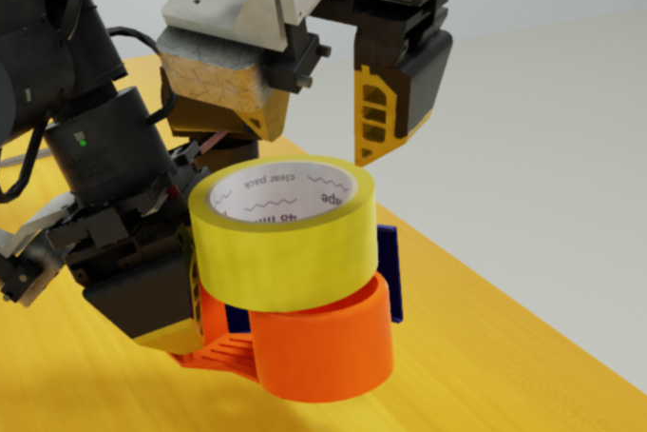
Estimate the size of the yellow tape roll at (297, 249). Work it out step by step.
Physical span ≈ 9.4 cm
Edges: (194, 243), (376, 223)
Apparent span = sqrt((376 - 194)^2 + (243 - 223)^2) = 183 px
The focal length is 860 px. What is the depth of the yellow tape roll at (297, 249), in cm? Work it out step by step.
Depth = focal length * physical span / apparent span = 860 * 9.4 / 183 = 44.2 cm
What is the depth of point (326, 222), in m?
0.417
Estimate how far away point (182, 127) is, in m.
0.730
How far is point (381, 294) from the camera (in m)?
0.440
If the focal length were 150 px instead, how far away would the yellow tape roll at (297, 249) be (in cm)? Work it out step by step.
Depth = focal length * physical span / apparent span = 150 * 9.4 / 183 = 7.7 cm
